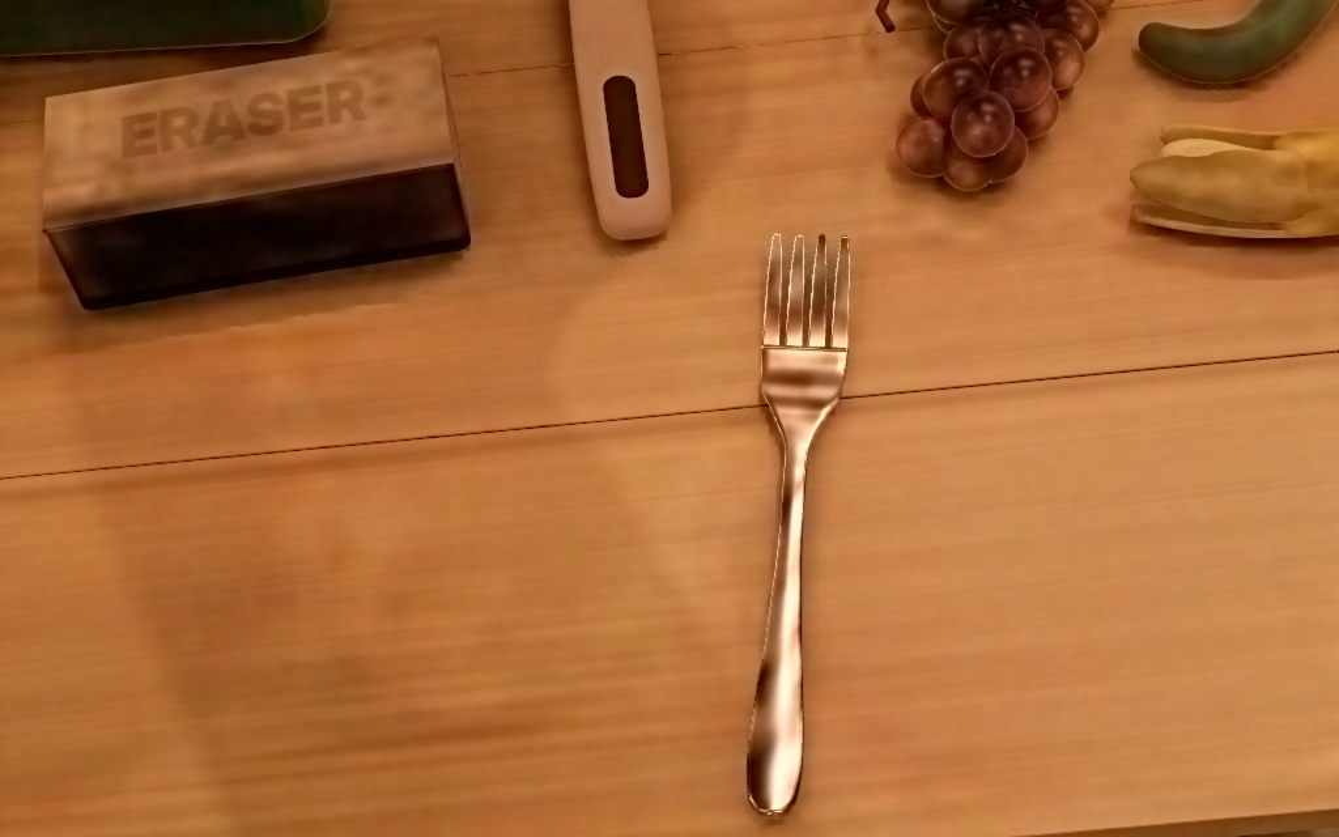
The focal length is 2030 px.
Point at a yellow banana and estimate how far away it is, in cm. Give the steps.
Position in the image: (1295, 203)
Edge pixels: (1233, 236), (1235, 129)
Size in the image = sqrt((1235 - 1233)^2 + (236 - 129)^2) = 107 px
Actual size: about 3.3 cm
Depth = focal length * actual size / size in the image = 2030 * 3.3 / 107 = 62.6 cm
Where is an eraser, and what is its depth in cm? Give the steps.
Position in the image: (178, 221)
Edge pixels: (43, 208), (457, 141)
Size in the image = sqrt((457 - 43)^2 + (208 - 141)^2) = 419 px
Actual size: about 12.9 cm
Depth = focal length * actual size / size in the image = 2030 * 12.9 / 419 = 62.5 cm
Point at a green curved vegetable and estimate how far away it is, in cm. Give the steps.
Position in the image: (1291, 25)
Edge pixels: (1150, 61), (1319, 26)
Size in the image = sqrt((1319 - 1150)^2 + (61 - 26)^2) = 173 px
Actual size: about 5.7 cm
Depth = focal length * actual size / size in the image = 2030 * 5.7 / 173 = 66.9 cm
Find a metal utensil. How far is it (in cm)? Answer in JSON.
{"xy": [806, 375], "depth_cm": 62.1}
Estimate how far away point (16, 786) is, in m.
0.564
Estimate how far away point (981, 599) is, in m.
0.577
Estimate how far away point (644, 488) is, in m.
0.605
